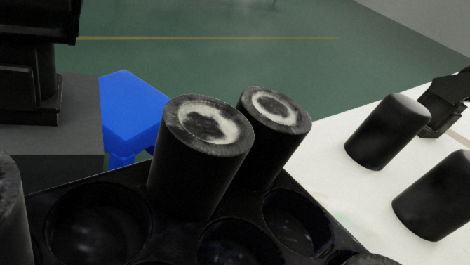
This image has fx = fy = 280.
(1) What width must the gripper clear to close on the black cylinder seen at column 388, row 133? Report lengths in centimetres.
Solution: 5.9 centimetres
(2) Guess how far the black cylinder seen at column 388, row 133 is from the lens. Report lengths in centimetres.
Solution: 34.9 centimetres
